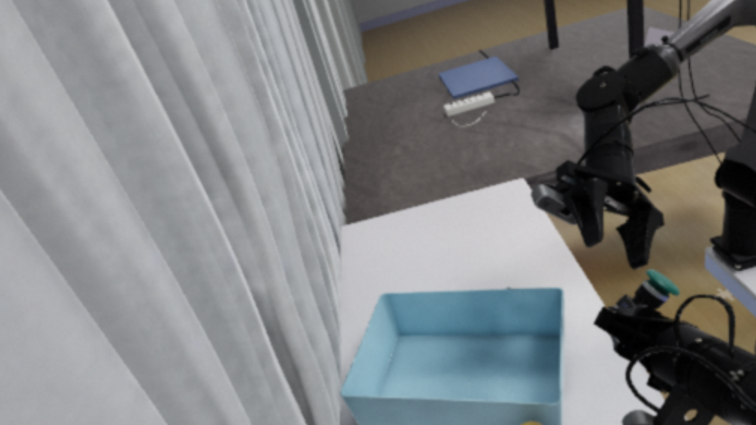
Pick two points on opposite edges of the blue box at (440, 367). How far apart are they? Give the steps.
Actual span ≈ 33.4 cm
Opposite edges: (350, 367), (564, 367)
Apparent span = 564 − 350 = 214 px
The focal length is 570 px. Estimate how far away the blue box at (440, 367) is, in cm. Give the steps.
Depth = focal length × actual span / apparent span = 570 × 33.4 / 214 = 89.0 cm
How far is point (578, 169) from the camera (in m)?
0.661
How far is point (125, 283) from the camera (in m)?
0.323
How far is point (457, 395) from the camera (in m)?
0.904
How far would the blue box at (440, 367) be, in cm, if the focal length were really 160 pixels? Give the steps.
Depth = focal length × actual span / apparent span = 160 × 33.4 / 214 = 25.0 cm
